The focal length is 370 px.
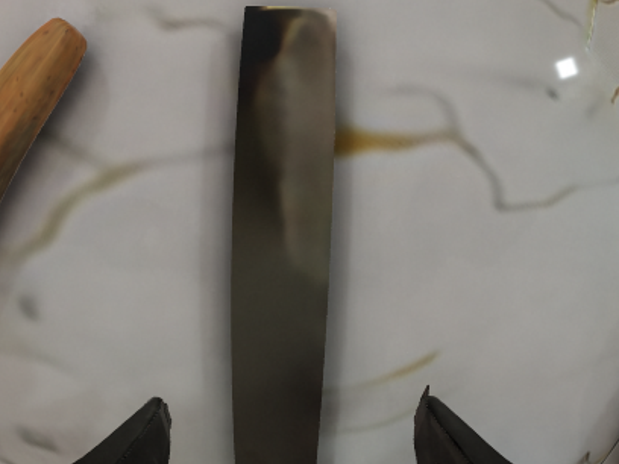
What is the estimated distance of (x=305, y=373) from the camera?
0.130 metres

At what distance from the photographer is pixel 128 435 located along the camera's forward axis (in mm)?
69

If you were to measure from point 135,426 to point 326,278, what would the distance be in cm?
7.8

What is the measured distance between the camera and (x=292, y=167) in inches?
4.90

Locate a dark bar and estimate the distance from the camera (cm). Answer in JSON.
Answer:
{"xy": [305, 50], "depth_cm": 12.2}

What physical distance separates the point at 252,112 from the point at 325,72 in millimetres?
29

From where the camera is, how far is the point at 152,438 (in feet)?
0.251

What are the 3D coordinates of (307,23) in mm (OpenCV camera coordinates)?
(0, -76, 121)

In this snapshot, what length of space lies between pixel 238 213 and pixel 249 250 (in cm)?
1.3

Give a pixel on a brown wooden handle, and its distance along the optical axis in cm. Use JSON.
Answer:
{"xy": [38, 82], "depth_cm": 10.9}

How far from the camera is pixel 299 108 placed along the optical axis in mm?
123

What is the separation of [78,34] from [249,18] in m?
0.071

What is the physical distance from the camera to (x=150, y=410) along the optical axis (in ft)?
0.269

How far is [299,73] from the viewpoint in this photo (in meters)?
0.122

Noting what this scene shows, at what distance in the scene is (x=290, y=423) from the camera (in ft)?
0.430

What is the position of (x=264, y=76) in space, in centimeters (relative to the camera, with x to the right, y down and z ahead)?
(-1.5, -5.4, 12.2)
